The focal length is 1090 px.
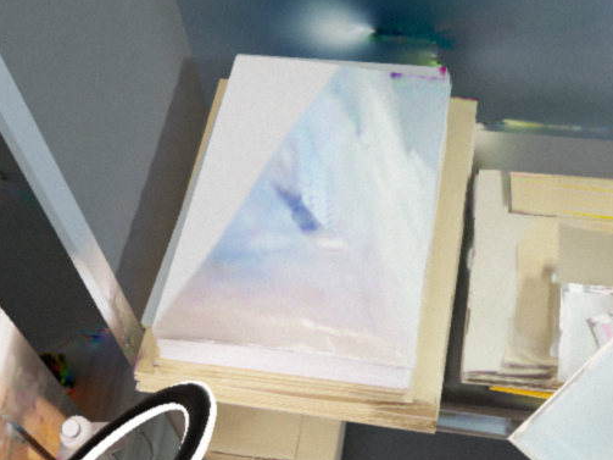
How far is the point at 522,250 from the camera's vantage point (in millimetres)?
1051

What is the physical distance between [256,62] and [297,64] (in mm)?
41

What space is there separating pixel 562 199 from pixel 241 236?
1.088 ft

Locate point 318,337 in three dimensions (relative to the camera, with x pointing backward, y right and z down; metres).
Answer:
(-0.889, 0.010, 0.087)

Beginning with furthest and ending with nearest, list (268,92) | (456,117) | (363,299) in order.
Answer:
(456,117), (268,92), (363,299)

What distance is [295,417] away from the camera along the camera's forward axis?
1.29m

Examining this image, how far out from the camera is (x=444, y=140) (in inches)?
42.70

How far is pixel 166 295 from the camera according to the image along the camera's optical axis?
3.023ft

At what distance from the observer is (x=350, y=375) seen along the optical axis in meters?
0.93

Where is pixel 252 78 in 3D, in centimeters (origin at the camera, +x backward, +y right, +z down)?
(-105.0, -5.2, -14.6)

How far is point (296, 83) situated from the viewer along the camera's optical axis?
104.2cm

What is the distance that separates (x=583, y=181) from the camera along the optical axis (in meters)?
1.08

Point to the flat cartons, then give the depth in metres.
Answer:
(458, 165), 1.102 metres

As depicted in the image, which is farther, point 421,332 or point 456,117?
point 456,117

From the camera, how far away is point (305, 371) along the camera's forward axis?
945mm

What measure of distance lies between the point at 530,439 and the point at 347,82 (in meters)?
0.37

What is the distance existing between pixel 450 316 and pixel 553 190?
0.16m

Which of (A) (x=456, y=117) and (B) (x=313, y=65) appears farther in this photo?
(A) (x=456, y=117)
